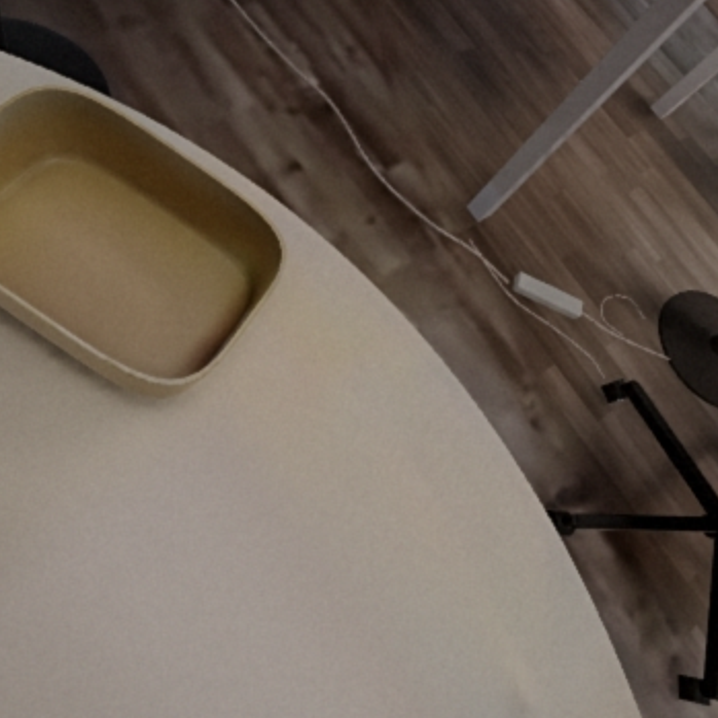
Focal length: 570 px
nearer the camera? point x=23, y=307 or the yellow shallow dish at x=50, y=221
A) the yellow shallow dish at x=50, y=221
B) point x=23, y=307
B)
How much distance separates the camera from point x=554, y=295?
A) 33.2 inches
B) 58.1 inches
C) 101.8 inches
B)
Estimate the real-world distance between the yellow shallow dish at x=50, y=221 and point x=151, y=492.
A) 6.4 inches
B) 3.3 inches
A)
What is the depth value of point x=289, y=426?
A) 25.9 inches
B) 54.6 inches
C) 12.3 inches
C)
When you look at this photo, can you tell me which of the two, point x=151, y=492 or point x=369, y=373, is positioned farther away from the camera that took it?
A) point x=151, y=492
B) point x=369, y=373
B)
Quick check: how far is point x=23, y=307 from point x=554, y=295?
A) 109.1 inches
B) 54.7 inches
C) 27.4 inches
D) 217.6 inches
B)
